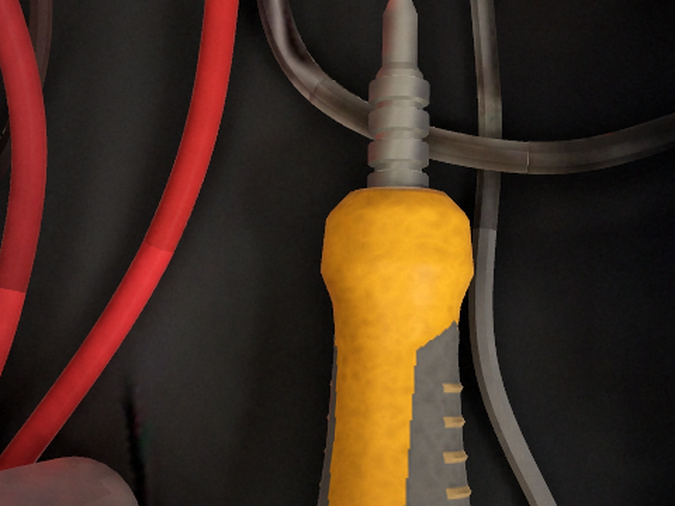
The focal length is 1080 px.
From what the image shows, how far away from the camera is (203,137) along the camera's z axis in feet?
0.374

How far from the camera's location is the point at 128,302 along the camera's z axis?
0.114m

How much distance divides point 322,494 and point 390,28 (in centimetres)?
4.7

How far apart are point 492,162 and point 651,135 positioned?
0.016 metres

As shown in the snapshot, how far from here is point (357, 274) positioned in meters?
0.103

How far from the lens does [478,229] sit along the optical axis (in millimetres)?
115

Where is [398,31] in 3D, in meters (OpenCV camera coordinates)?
(0.006, -0.023, 0.111)

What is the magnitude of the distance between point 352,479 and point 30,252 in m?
0.039

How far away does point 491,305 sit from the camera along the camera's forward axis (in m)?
0.114

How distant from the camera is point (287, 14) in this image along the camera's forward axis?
117mm

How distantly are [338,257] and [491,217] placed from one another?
0.020 meters

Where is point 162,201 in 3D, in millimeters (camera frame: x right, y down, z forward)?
(-19, -5, 115)

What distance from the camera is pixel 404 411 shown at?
102 millimetres

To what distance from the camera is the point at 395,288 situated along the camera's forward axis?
102 millimetres
